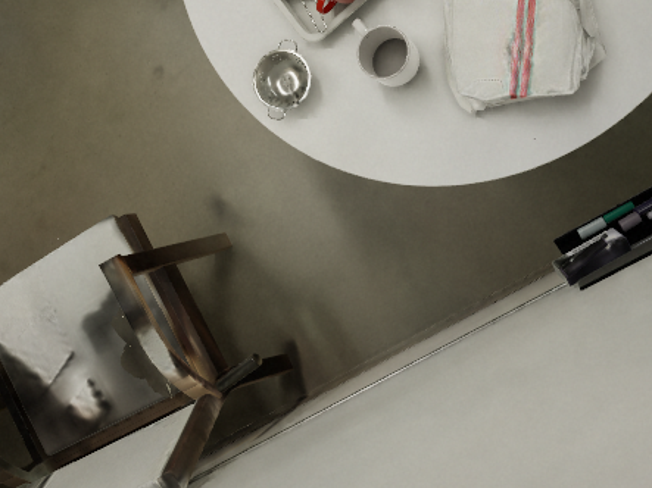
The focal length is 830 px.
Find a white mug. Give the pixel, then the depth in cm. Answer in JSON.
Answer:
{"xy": [387, 62], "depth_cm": 134.7}

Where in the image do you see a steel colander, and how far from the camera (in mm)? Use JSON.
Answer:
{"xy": [273, 68], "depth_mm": 1391}

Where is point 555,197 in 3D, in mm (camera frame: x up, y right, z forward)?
(111, 551, 1994)

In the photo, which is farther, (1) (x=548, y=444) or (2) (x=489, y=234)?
(2) (x=489, y=234)

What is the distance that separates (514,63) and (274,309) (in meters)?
1.153

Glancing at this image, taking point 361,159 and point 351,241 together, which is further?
point 351,241

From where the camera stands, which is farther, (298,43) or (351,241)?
(351,241)

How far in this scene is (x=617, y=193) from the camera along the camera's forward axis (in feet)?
6.415

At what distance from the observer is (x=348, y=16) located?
4.394ft

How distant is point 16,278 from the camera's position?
194.4 cm

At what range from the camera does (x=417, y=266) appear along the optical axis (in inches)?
82.52

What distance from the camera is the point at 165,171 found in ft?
7.427

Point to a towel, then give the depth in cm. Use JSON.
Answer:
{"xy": [549, 43], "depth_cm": 121.2}

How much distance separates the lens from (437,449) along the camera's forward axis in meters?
0.794

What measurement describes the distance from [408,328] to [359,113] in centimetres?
87.1

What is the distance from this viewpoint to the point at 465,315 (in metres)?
2.008

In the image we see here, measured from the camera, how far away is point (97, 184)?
2.322 meters

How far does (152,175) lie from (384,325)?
29.73 inches

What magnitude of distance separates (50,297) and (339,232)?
28.46 inches

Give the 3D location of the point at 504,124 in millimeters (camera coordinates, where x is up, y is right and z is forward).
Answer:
(189, 280, 1310)
